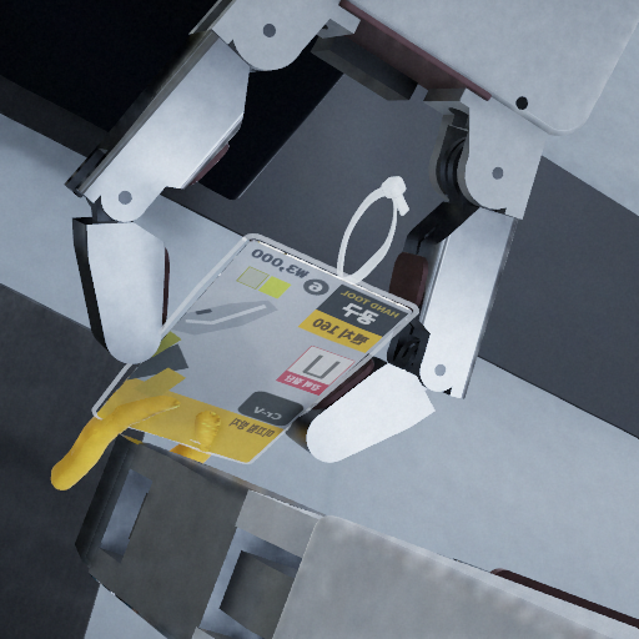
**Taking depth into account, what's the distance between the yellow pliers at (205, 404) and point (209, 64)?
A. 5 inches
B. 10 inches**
A.

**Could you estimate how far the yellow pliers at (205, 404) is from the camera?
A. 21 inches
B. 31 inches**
A.

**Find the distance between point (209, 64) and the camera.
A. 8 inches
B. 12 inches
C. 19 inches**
C.

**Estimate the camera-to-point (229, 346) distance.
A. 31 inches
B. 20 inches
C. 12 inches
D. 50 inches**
B.

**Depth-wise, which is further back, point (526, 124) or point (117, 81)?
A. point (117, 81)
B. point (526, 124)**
A.

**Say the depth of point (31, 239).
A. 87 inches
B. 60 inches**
A.

